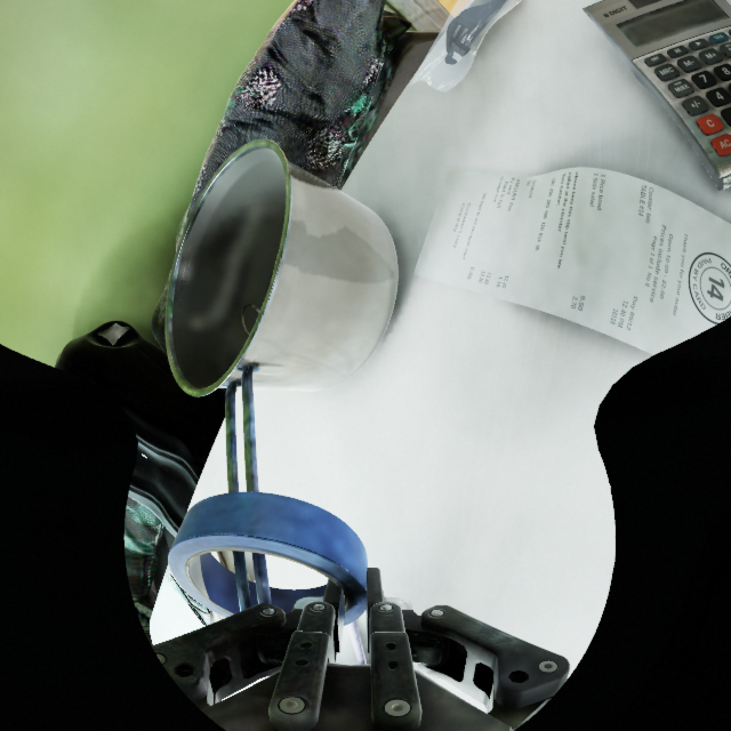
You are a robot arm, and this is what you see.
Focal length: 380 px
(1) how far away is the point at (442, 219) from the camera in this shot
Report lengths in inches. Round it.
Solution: 9 in.
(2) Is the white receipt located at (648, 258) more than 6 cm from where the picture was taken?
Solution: Yes.
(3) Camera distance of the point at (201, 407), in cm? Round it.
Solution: 66 cm.
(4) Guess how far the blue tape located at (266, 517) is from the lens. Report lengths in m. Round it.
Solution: 0.14 m.
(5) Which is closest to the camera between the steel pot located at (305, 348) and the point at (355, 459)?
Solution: The steel pot located at (305, 348).
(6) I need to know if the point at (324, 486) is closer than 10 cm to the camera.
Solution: No.
